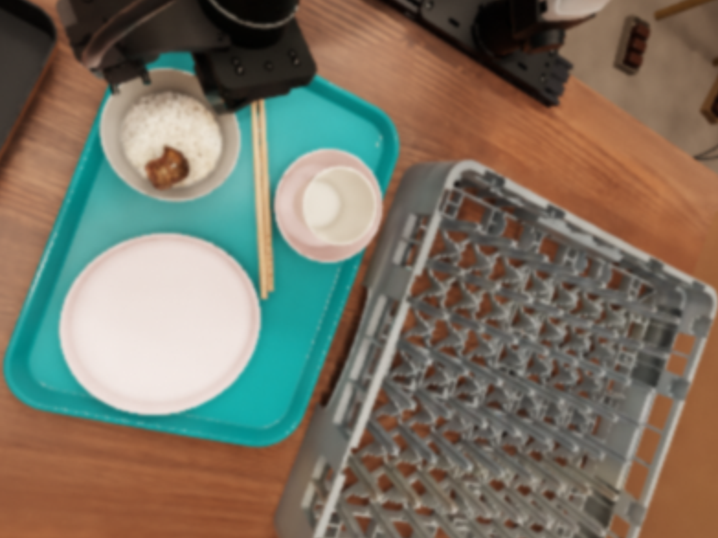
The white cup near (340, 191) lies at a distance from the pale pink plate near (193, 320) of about 21.1 centimeters.
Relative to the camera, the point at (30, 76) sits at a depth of 42.2 centimeters.
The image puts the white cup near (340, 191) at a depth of 52.6 centimeters.
